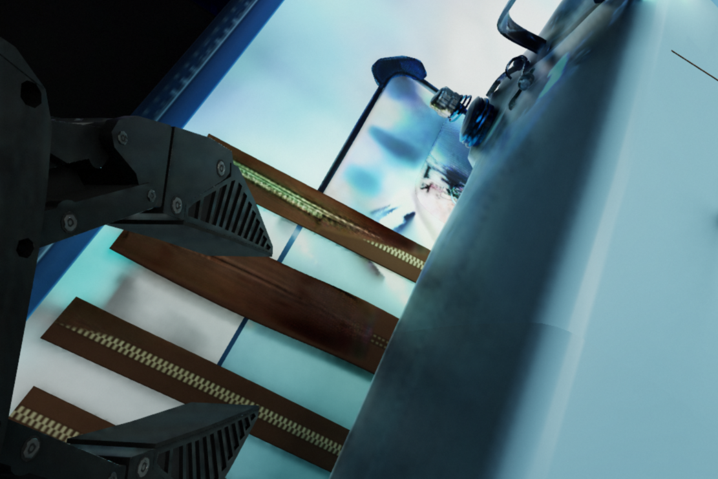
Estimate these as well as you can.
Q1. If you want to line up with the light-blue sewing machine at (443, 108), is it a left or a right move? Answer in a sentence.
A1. The light-blue sewing machine at (443, 108) lies to the gripper's right.

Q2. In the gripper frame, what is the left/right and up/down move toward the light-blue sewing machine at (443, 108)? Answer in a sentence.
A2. The in-plane displacement from the gripper axis to the light-blue sewing machine at (443, 108) amounts to 0.083 m to the right and 0.094 m up.

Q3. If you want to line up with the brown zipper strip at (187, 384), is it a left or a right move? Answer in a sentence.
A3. The brown zipper strip at (187, 384) lies to the gripper's left.

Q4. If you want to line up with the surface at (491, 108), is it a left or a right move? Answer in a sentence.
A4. The surface at (491, 108) lies to the gripper's right.

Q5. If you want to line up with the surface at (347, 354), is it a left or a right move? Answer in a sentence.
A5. The surface at (347, 354) lies to the gripper's right.

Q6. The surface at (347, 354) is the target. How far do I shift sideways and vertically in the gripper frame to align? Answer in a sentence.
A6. In the tool frame, pointing the fingers straight at the surface at (347, 354) calls for a shift of 0.023 m to the right and 0.015 m down.

